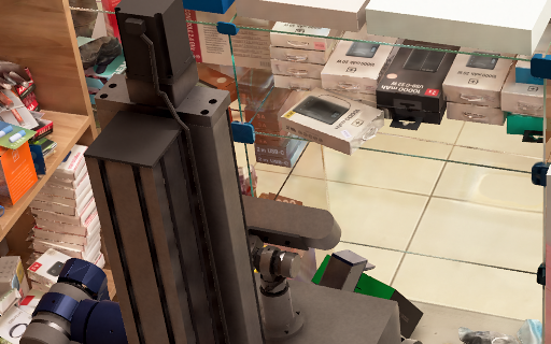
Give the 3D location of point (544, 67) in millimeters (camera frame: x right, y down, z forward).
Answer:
(383, -150, 2049)

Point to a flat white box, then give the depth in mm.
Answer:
(39, 223), 2532 mm

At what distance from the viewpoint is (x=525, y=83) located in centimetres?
223.5

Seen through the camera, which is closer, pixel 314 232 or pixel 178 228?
pixel 178 228

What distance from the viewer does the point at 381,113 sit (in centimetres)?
229.6

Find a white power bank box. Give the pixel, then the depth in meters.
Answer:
[351,127], 2.273 meters

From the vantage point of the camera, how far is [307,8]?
2168mm

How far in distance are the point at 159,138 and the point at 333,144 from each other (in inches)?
32.49

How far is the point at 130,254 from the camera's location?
1.533 meters

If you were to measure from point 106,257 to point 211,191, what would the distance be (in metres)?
1.114

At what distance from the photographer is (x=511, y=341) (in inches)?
106.16

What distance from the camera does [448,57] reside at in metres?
2.359

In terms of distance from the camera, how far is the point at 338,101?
2333 millimetres

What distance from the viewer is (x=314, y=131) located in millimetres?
2284

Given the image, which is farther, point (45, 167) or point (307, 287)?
point (45, 167)

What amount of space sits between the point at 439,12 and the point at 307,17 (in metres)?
0.209

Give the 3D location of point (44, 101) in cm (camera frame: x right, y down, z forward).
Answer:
(-39.1, -11.9, 243.1)

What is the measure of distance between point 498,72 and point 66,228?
2.626 ft
